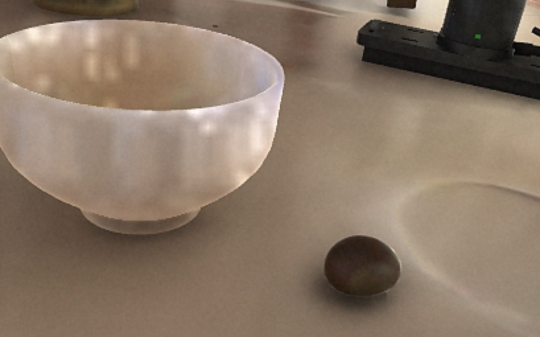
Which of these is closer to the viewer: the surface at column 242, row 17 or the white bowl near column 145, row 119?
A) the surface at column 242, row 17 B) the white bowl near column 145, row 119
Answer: B
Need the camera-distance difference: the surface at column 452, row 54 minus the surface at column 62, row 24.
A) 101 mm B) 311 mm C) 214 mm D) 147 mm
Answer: C
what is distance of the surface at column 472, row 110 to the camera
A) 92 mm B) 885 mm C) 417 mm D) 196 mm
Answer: C
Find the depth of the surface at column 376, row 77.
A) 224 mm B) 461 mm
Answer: B
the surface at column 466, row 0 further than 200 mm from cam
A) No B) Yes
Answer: B
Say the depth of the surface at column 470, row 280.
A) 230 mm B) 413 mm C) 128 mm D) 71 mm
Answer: A
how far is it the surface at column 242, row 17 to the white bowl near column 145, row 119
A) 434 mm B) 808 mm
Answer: A
